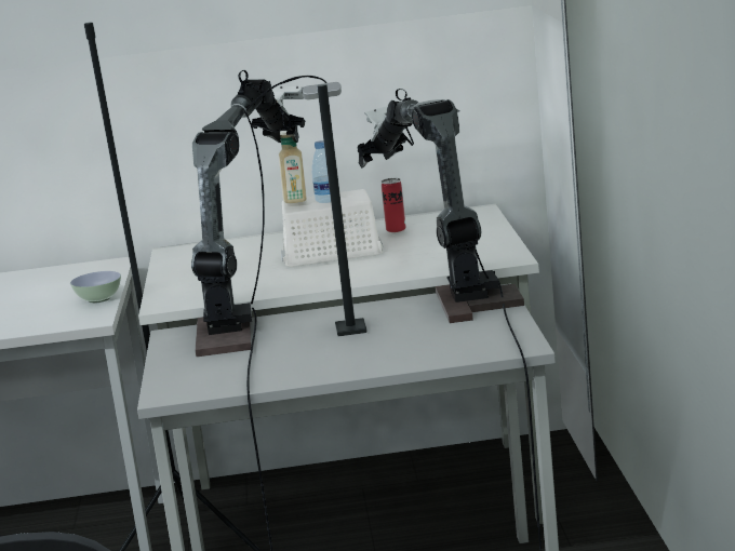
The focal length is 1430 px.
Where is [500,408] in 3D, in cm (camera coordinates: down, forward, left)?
(39.8, 426.9, -39.8)

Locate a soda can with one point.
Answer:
(392, 225)

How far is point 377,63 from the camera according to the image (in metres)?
4.008

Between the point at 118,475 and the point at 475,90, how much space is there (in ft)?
5.133

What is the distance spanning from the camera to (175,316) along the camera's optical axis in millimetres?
3543

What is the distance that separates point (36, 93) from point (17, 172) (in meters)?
0.231

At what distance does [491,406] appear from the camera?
171.05 inches

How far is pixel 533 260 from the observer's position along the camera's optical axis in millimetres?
3611

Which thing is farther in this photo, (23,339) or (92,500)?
(92,500)

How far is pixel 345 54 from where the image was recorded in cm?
399.3

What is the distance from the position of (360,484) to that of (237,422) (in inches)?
16.59

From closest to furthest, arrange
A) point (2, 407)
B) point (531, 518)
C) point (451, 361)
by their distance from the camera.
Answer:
point (451, 361) → point (531, 518) → point (2, 407)

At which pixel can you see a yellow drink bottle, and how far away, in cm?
[290,168], 377.2 cm

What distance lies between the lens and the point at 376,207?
4130 mm

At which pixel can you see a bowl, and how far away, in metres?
(103, 286), 3.622 metres

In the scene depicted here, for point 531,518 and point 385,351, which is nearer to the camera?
point 385,351

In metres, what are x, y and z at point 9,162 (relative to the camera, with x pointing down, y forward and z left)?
(-0.316, 3.998, 1.002)

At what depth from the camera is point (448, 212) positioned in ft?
11.188

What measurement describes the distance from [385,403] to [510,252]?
2.685ft

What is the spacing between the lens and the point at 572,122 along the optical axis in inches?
144.27
